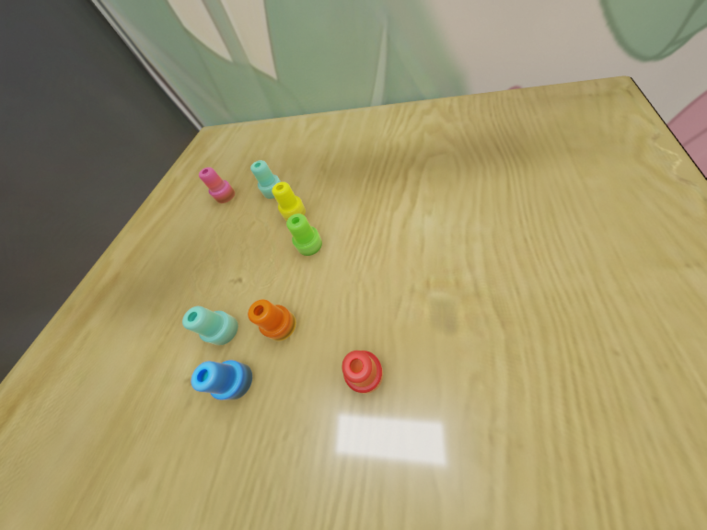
- Point (198, 324) is how far from the camera?
- It's roughly 0.177 metres from the lens.
- The blue stepped cylinder located at (221, 382) is how far from the camera?
- It's roughly 0.159 metres from the lens.
- The green stepped cylinder located at (307, 235) is how far from the camera?
- It's roughly 0.218 metres from the lens.
- The teal stepped cylinder located at (260, 171) is how far from the camera?
- It's roughly 0.261 metres from the lens.
- The pink stepped cylinder located at (224, 193) is how far from the camera?
- It's roughly 0.292 metres from the lens.
- The orange stepped cylinder located at (267, 314) is how far from the camera?
- It's roughly 0.170 metres from the lens.
- How distant is the red stepped cylinder located at (359, 379) from the blue stepped cylinder located at (221, 382)?
- Roughly 0.094 metres in a straight line.
- Pick the nearer of the yellow stepped cylinder located at (282, 195) and the red stepped cylinder located at (359, 379).
- The red stepped cylinder is closer.
